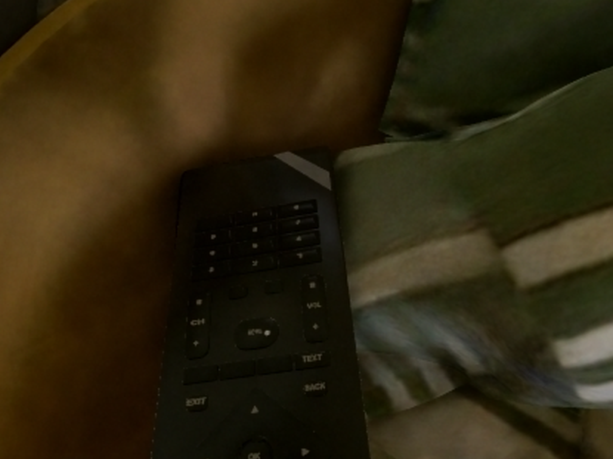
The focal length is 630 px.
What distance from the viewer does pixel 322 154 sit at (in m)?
0.22

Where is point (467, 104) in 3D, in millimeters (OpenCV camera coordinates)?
(57, -45, 225)

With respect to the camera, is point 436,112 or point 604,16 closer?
point 604,16

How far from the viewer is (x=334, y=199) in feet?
0.67

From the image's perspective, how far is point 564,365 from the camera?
0.13 m

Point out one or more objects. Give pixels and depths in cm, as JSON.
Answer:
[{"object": "black remote control", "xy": [250, 393], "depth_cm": 16.3}]

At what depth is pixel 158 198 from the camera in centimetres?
22.6

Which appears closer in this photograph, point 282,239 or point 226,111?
point 282,239

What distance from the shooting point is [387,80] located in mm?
240

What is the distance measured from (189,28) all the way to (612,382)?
0.15 metres

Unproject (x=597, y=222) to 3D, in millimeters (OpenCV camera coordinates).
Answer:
(62, -2, 138)

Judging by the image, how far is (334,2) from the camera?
0.22 m

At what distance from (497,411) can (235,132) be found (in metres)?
0.13

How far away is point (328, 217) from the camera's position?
0.20 metres

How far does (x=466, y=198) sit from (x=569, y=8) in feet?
0.28

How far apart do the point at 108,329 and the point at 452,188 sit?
12.5cm

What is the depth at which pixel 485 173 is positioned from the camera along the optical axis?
16.6cm

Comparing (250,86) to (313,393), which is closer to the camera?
(313,393)
